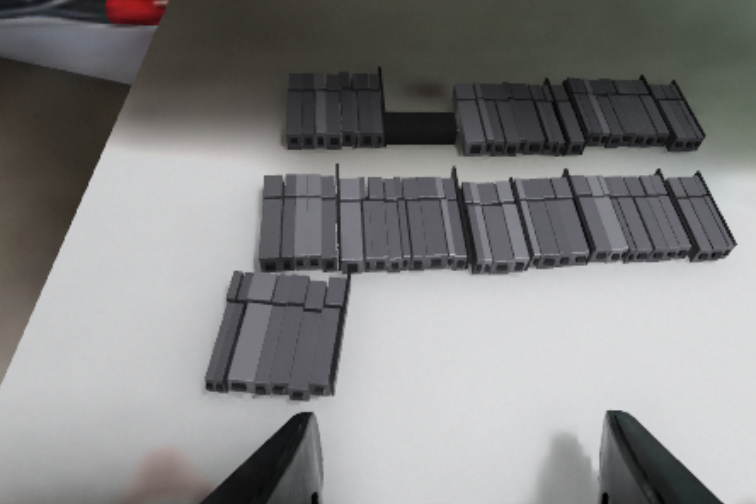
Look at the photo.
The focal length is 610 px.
Compared with the fingertips, the grey rectangular block at pixel <247, 373> sits off to the side by 3.7 centimeters left.
To line the gripper up with the spot at <332, 194>, it should move 2.8 centimeters left and 2.3 centimeters up.
In this camera frame, the fingers aim at the spot at <515, 133> once they move up.
I can touch the spot at <676, 181> with my fingertips by moving 5.6 centimeters right, 1.9 centimeters up and 6.9 centimeters forward.
Depth-wise, along the approach, the grey rectangular block at pixel <247, 373> lies in front of the fingers by 1.1 centimeters.
Only counting the approach direction, the spot at <332, 194> is forward of the fingertip plane by 5.0 centimeters.
